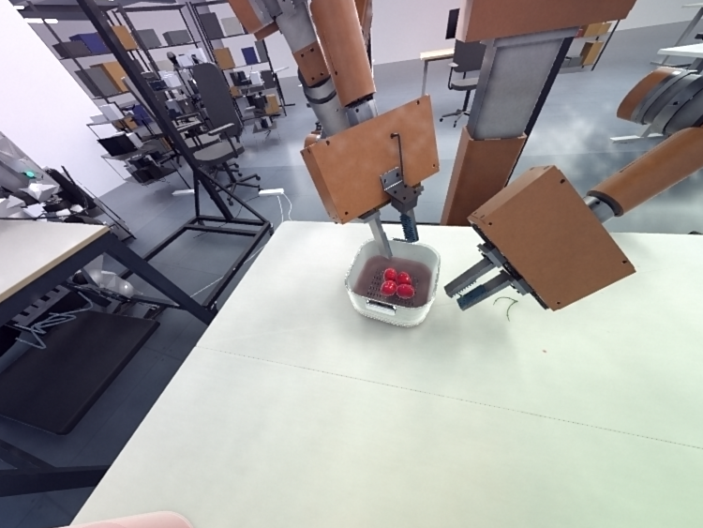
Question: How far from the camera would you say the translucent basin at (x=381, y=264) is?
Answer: About 44.2 centimetres

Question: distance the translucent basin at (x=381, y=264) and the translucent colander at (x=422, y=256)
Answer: About 8.4 centimetres

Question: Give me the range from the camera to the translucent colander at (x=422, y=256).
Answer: About 41.8 centimetres

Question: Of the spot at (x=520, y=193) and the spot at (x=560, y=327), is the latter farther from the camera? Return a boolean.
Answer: True

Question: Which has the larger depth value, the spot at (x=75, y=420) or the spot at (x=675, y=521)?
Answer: The spot at (x=75, y=420)

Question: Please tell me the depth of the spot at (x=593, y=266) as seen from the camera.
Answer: About 23.8 centimetres

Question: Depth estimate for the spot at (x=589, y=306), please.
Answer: About 35.9 centimetres

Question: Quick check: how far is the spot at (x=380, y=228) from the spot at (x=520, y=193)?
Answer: About 15.8 centimetres

